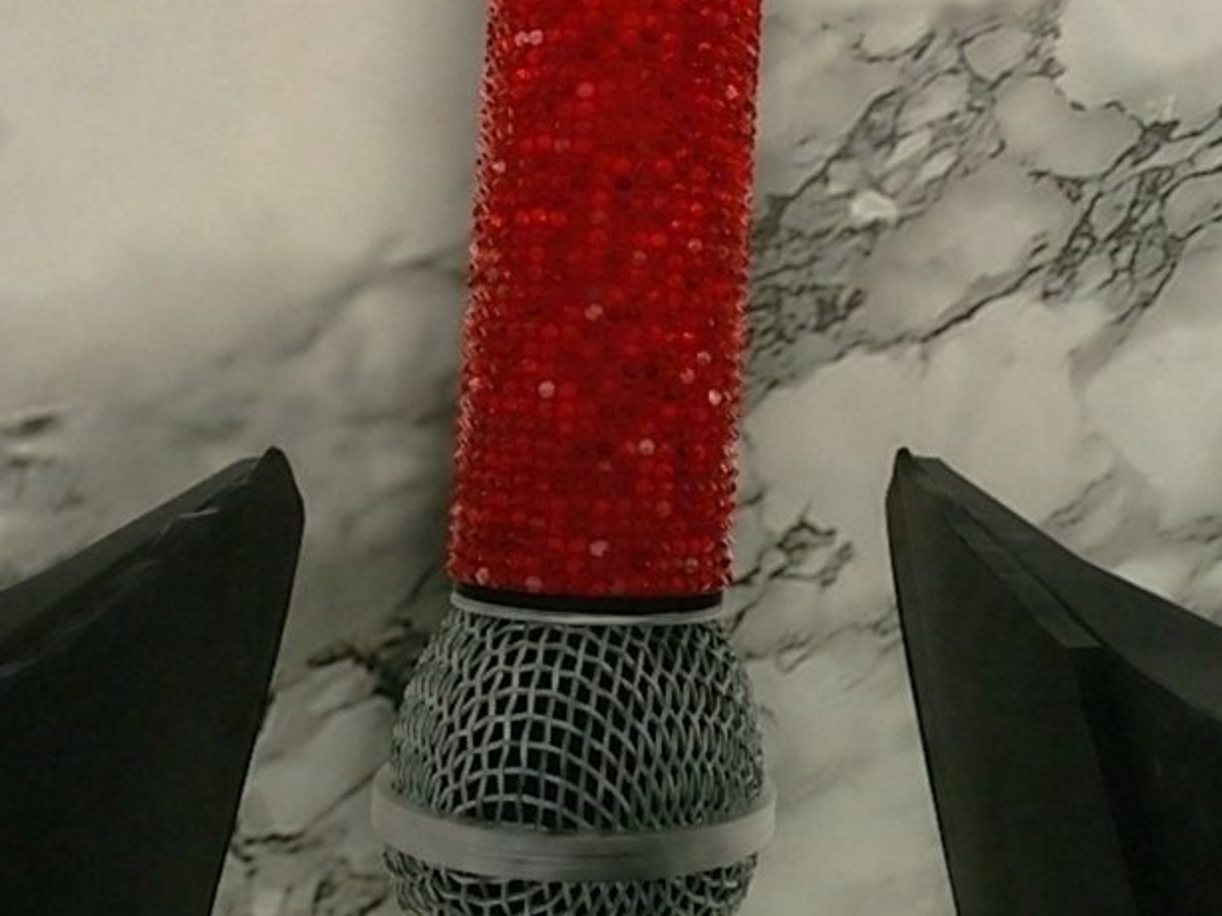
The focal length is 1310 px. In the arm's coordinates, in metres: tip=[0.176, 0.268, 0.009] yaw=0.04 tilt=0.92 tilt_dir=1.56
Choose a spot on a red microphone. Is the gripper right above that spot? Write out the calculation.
Red microphone: pixel (626, 251)
Spot straight below the gripper: (579, 430)
Offset right in the picture: about 0.006 m
Offset up in the picture: about 0.024 m
Picture right, in the arm's axes = (cos(yaw), sin(yaw)) = (cos(0.04), sin(0.04)) = (0.999, 0.040)
Picture up, in the arm's axes = (-sin(yaw), cos(yaw)) = (-0.040, 0.999)
Move = offset right * picture right + offset up * picture up = 0.006 * (0.999, 0.040) + 0.024 * (-0.040, 0.999) = (0.005, 0.024) m
Goal = tip + move = (0.176, 0.268) + (0.005, 0.024) = (0.181, 0.292) m
Length of the move = sqrt(0.005^2 + 0.024^2) = 0.025 m
Lined up (within 0.02 m)? 0.025 >= 0.02, so no
